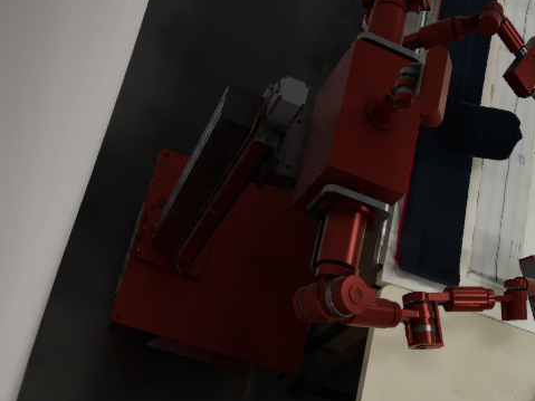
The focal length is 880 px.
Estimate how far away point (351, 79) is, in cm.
176.8
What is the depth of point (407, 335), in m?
1.94
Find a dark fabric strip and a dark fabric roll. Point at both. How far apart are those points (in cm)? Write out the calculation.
Dark fabric strip: pixel (430, 183), depth ~ 230.4 cm
Dark fabric roll: pixel (489, 127), depth ~ 226.7 cm
Difference in the image plane ~ 20.3 cm
Depth difference = 230.4 - 226.7 = 3.7 cm
Total distance = sqrt(difference in the image plane**2 + depth difference**2) = sqrt(20.3**2 + 3.7**2) = 20.6 cm
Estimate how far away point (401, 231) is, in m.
2.25
